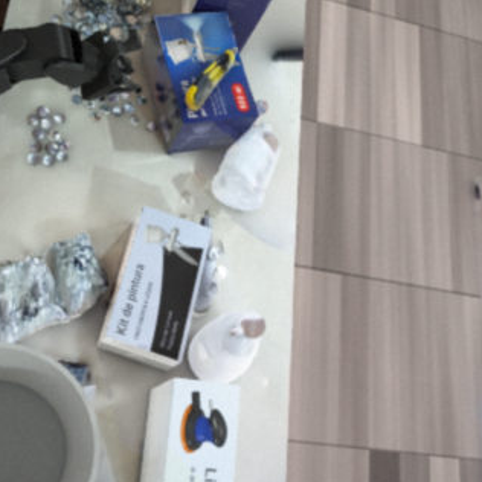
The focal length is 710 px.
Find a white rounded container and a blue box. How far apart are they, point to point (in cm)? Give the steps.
White rounded container: pixel (229, 333), depth ≈ 102.6 cm
Blue box: pixel (171, 78), depth ≈ 121.1 cm
Gap in the image plane ≈ 41.7 cm
Depth gap = 121.1 - 102.6 = 18.5 cm
Distance = sqrt(gap in the image plane^2 + depth gap^2) = sqrt(41.7^2 + 18.5^2) = 45.6 cm
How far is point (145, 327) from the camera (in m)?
1.081
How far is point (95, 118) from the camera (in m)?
1.281
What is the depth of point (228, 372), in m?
1.105
